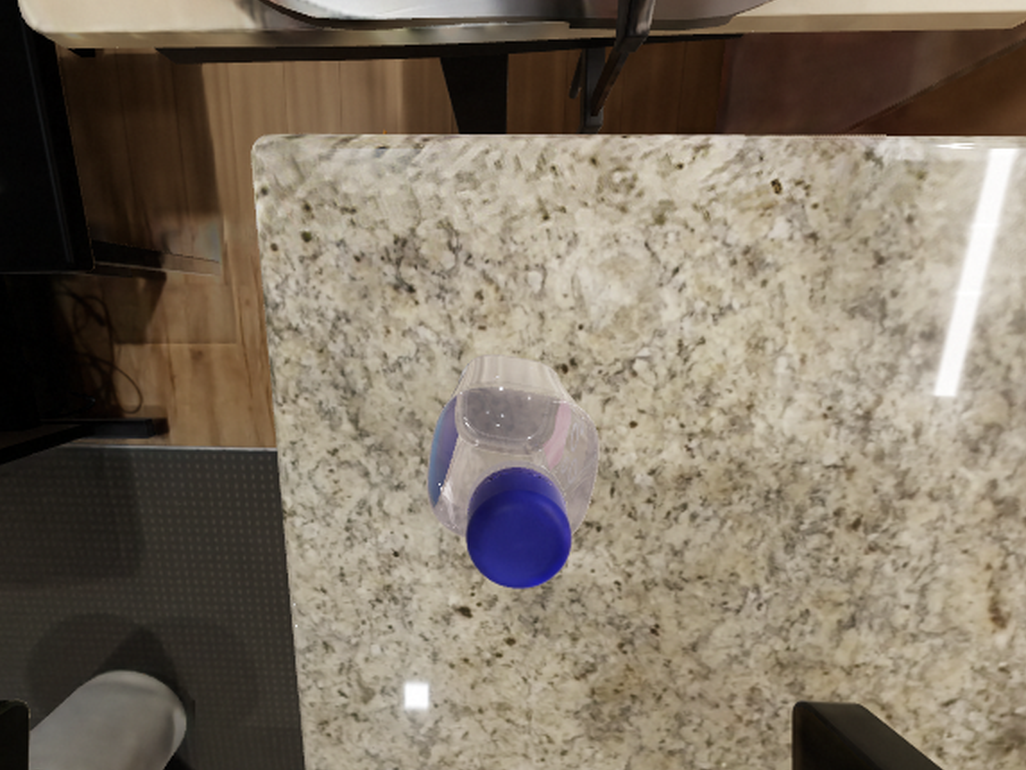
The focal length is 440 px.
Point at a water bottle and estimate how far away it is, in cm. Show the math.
Position in the image: (545, 421)
Edge pixels: (429, 445), (599, 445)
Size in pixels = 599 − 429 = 170 px
Actual size ≈ 6.4 cm
Depth = focal length × actual size / size in pixels = 440 × 6.4 / 170 = 16.6 cm
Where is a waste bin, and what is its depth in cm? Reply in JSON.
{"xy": [140, 733], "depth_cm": 121.7}
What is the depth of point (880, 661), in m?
0.329
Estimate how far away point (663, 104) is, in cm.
101.5
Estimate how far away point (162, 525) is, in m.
1.276
